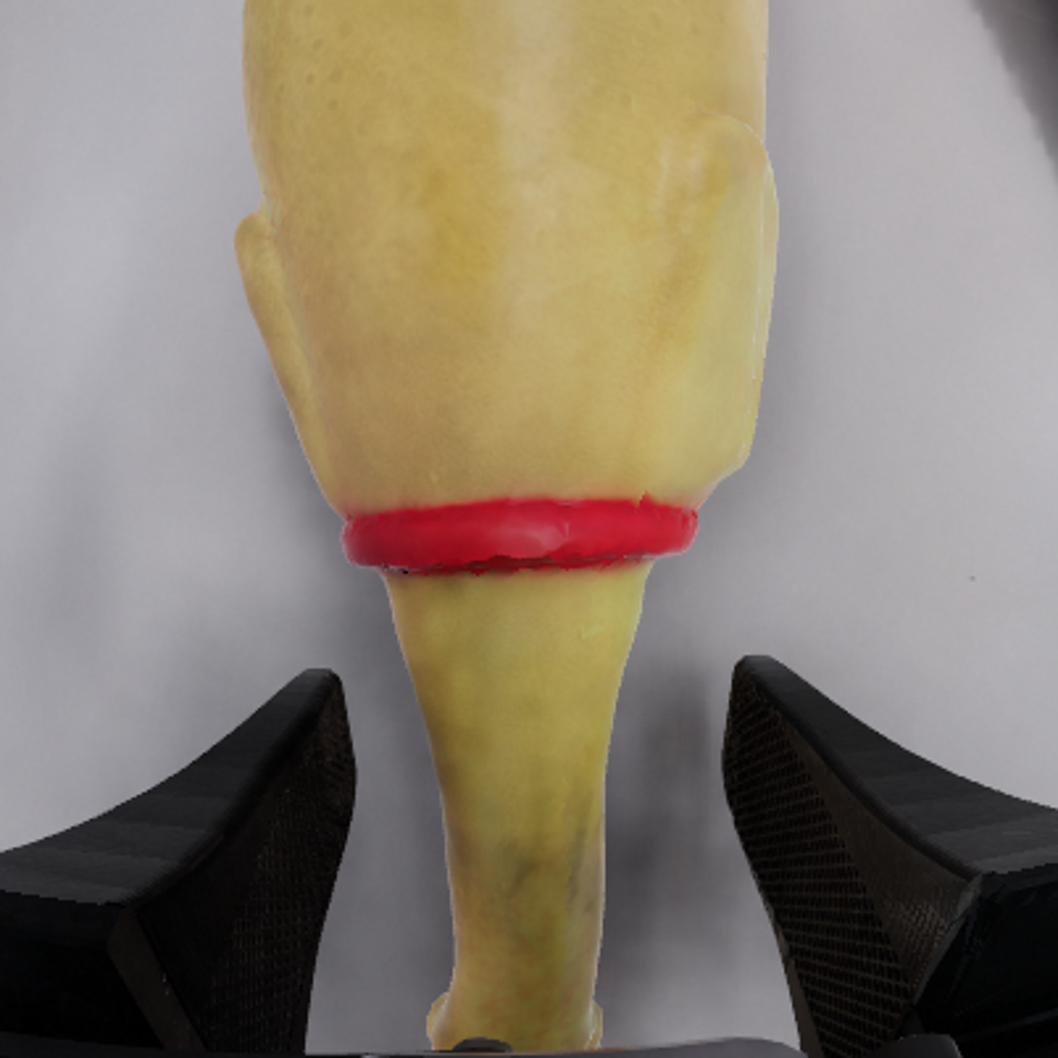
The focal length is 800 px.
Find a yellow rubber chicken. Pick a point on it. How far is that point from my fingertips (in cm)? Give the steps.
Where the fingertips would meet: pixel (538, 714), depth ≈ 12.1 cm
Yellow rubber chicken: pixel (480, 190), depth ≈ 8.2 cm
Forward = object depth - fingertip depth = 8.2 - 12.1 = -3.9 cm
Right of the fingertips ≈ -0.6 cm
Down from the fingertips ≈ -6.4 cm
Distance = √(forward² + right² + down²) = √((-3.9)² + (-0.6)² + (-6.4)²) = 7.5 cm
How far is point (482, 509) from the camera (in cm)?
9.5
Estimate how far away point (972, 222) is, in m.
0.12
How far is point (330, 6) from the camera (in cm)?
7.9
